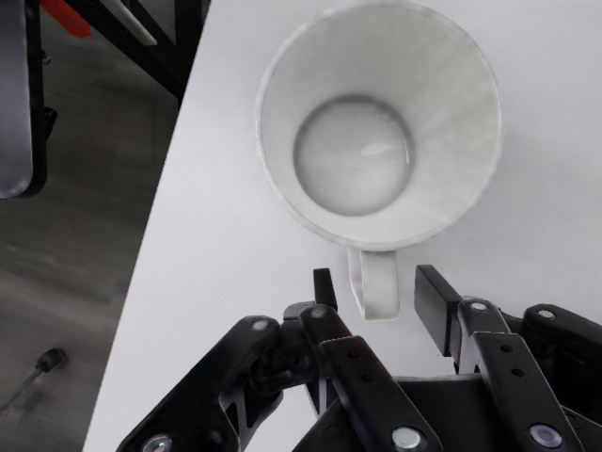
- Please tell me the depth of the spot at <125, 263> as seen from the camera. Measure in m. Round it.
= 1.10
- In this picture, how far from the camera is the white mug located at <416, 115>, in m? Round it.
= 0.20
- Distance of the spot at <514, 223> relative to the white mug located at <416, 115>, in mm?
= 95
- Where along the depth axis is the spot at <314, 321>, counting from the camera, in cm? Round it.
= 12
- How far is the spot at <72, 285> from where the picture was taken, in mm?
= 1107
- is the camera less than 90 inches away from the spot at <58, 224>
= Yes.
